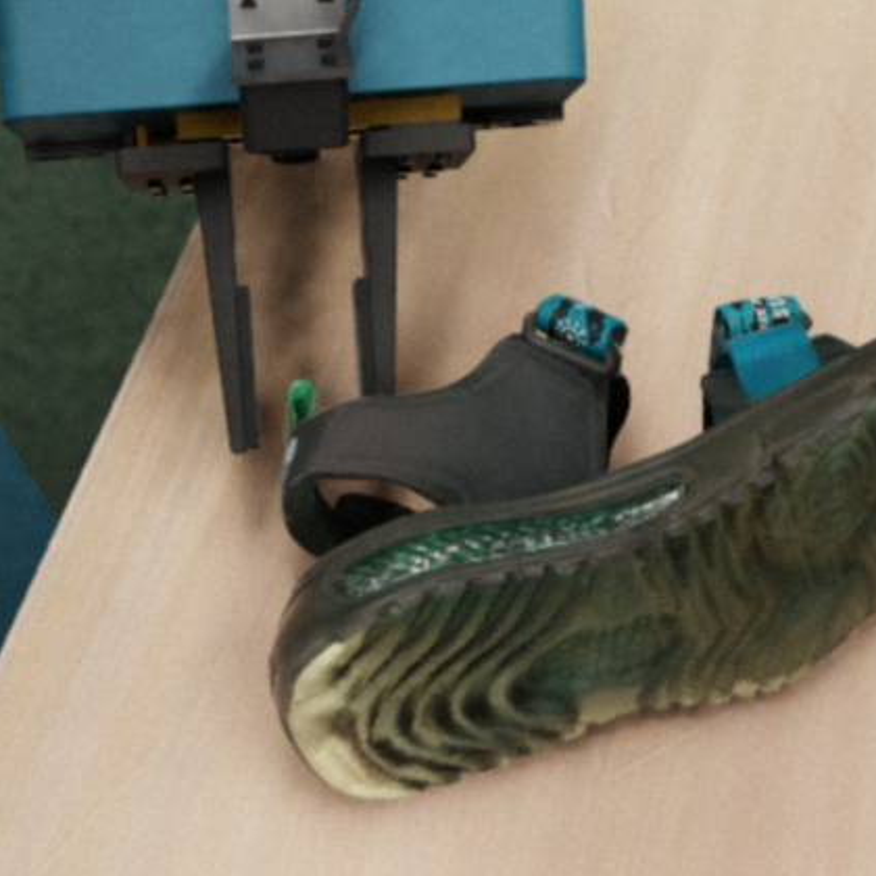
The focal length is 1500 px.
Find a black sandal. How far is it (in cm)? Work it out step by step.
Location: (741, 593)
Edges: (572, 298), (690, 704)
Size in the image = √((690 - 572)² + (704 - 298)²) = 423 px
True size ≈ 10.5 cm
Distance = focal length · true size / size in the image = 1500 · 10.5 / 423 = 37.2 cm
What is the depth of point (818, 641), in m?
0.38
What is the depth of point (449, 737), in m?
0.36
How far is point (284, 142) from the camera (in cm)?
33.3
